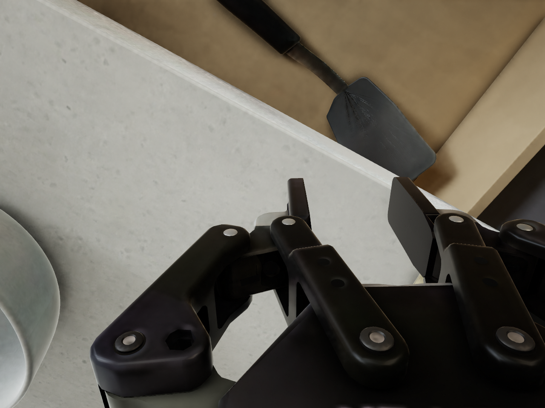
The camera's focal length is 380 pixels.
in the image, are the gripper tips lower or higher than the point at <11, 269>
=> Higher.
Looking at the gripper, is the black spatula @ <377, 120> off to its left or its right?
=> Right.
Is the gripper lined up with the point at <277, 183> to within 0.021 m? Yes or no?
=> No.
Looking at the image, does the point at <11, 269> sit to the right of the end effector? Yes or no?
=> No.
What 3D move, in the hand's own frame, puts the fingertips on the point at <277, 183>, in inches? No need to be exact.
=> Left: 1 in; down: 1 in; forward: 3 in.
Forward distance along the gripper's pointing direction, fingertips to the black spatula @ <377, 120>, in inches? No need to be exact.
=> 9 in.
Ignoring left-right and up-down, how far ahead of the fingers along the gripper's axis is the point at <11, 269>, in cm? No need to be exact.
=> 3 cm.
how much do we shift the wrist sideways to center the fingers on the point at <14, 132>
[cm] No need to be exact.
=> Left: 19 cm.
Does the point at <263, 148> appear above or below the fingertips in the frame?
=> Above.
